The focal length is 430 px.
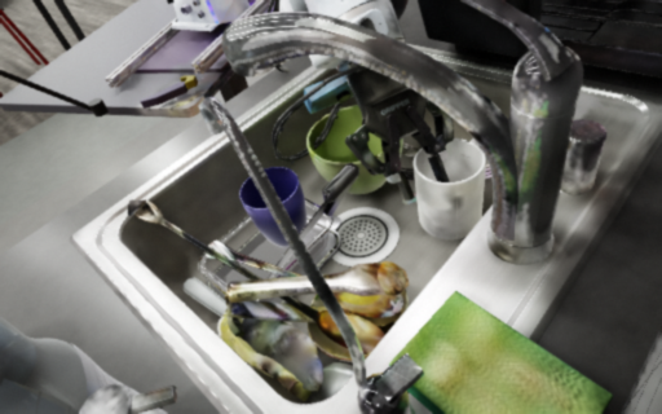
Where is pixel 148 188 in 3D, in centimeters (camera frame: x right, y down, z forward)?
(-24.1, -2.5, 56.9)

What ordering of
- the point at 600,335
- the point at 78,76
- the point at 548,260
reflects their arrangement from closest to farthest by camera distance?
the point at 600,335
the point at 548,260
the point at 78,76

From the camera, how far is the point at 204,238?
0.643m

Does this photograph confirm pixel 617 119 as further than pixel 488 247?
Yes

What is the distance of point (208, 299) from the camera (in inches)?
22.89

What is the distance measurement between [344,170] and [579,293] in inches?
12.26

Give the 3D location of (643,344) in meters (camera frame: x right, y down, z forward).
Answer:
(0.230, 0.101, 0.319)

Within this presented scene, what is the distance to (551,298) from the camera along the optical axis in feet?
1.158

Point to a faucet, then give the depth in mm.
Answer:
(516, 142), 309 mm

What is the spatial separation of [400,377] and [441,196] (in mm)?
290

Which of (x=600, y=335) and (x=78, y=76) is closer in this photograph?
(x=600, y=335)

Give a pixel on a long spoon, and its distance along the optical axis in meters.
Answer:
(151,212), 0.543 meters

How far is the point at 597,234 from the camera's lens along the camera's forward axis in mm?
386

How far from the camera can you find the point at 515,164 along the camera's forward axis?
32.0 cm

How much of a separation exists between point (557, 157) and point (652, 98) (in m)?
0.291

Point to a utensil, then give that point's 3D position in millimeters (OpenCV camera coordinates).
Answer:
[331, 198], at (1, -11, 565)

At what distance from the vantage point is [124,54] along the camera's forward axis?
123.6 cm

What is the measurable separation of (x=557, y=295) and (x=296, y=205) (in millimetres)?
320

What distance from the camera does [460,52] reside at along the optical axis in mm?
657

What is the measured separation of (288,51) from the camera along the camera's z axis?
340 millimetres
